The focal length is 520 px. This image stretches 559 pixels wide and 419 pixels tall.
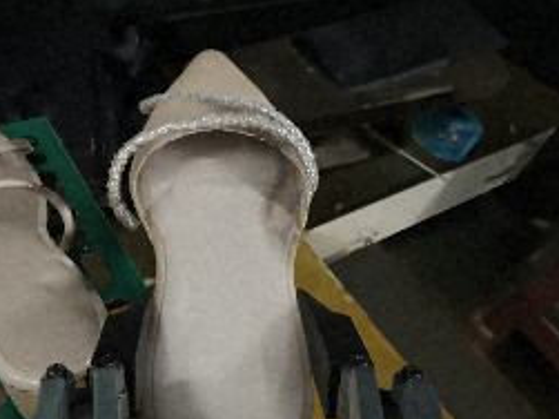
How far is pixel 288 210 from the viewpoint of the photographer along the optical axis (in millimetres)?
268

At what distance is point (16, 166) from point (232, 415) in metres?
0.290

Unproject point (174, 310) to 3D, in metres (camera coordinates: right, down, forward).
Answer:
(-0.040, 0.036, 0.188)

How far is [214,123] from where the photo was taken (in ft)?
0.886

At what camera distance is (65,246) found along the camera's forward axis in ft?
0.939

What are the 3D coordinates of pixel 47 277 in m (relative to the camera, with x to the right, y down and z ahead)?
(-0.120, 0.035, 0.254)

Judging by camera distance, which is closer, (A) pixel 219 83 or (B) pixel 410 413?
(B) pixel 410 413

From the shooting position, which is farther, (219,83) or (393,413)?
(219,83)

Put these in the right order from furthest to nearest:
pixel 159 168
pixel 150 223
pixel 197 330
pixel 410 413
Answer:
pixel 159 168, pixel 150 223, pixel 197 330, pixel 410 413

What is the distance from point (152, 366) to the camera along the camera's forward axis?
171 millimetres

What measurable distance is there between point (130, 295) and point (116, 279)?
0.015m

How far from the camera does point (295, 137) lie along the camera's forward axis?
27.2cm

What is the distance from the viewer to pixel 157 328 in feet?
0.598

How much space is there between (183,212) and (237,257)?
0.173 ft

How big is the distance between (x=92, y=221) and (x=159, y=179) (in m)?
0.107

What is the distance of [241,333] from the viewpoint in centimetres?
18.3

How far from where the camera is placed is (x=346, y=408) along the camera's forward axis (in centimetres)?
15.2

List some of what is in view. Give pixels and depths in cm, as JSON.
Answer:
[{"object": "beige pointed heeled shoe", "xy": [228, 230], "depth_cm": 24.3}]
